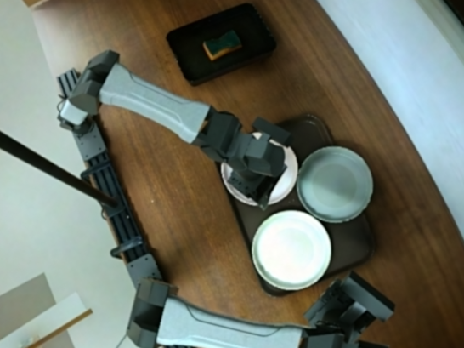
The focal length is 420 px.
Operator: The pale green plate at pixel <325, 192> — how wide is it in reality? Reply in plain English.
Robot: Something like 7.2 inches.
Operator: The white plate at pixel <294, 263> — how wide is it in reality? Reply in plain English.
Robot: Something like 7.3 inches.
